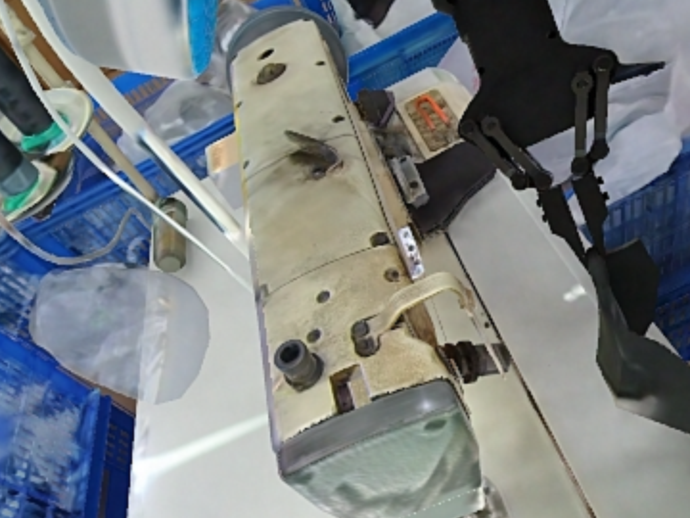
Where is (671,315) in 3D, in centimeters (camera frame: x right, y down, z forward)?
(63.1, 11.3, 102.4)

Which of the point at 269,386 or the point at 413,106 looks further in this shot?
the point at 413,106

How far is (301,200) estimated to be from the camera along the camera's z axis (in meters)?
0.326

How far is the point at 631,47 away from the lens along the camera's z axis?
865 mm

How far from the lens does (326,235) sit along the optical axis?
0.974 ft

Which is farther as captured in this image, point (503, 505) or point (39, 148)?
point (39, 148)

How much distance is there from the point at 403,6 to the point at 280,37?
1180mm

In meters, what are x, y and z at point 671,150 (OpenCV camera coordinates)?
(0.400, -0.130, 0.662)

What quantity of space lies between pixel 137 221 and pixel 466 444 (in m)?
1.597

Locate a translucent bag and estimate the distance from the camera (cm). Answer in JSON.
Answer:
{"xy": [96, 317], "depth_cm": 54.3}

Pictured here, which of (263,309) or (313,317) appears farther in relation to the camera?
(263,309)

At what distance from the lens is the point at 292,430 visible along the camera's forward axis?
0.223 meters

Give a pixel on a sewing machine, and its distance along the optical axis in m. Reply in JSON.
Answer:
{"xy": [342, 267], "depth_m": 0.275}

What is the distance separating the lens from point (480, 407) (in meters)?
0.438

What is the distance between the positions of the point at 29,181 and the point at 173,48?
1.208ft

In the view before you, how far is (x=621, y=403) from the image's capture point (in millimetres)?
319

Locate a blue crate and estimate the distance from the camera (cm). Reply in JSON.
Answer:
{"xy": [677, 273], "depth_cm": 91.1}

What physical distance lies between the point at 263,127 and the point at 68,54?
0.152 metres

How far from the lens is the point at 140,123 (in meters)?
0.310

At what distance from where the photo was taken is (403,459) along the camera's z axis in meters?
0.224
